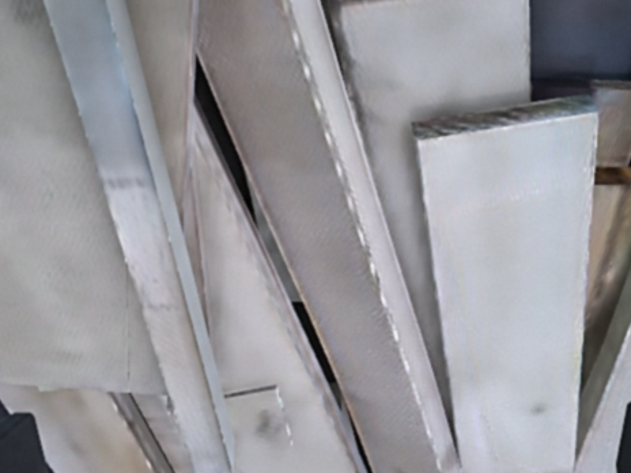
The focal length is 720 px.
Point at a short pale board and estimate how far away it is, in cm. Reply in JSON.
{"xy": [540, 159], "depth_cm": 25.8}
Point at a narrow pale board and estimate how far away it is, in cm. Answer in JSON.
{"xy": [325, 222], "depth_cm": 28.3}
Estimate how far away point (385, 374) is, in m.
0.339
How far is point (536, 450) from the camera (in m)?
0.381
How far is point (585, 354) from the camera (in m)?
0.391
